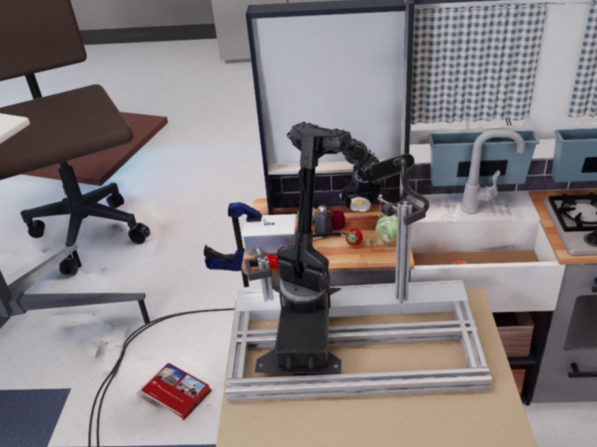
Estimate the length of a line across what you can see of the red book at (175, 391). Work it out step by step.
Physical size ≈ 11.4 cm
Opposite edges: (165, 406), (188, 373)
Apparent size = √((188 − 165)² + (406 − 373)²) = 40 px
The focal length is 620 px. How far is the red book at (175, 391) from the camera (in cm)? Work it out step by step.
Distance = focal length × physical size ÷ apparent size = 620 × 11.4 ÷ 40 = 176.7 cm
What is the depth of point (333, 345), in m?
1.228
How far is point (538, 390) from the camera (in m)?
1.644
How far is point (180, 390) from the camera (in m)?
1.775
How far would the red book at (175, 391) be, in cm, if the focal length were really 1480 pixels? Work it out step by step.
Distance = focal length × physical size ÷ apparent size = 1480 × 11.4 ÷ 40 = 421.8 cm
